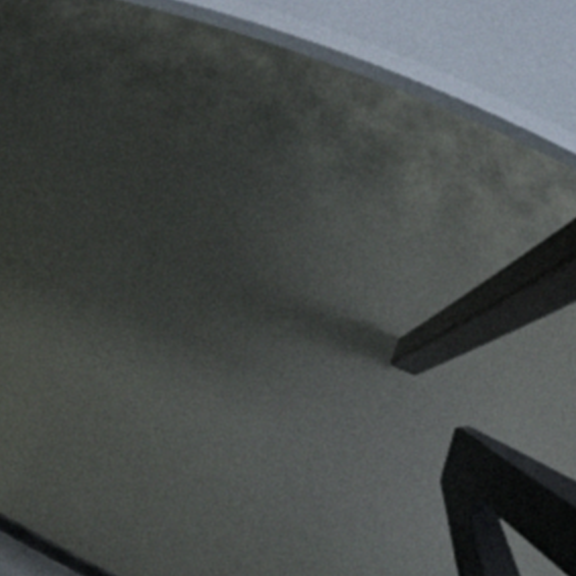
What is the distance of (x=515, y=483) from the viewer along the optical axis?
0.305 ft

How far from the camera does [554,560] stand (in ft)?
0.27

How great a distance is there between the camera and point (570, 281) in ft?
1.79

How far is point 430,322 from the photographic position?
34.75 inches

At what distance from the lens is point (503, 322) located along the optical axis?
68.9 centimetres

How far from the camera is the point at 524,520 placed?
0.295ft

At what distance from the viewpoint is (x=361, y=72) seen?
28.9 centimetres
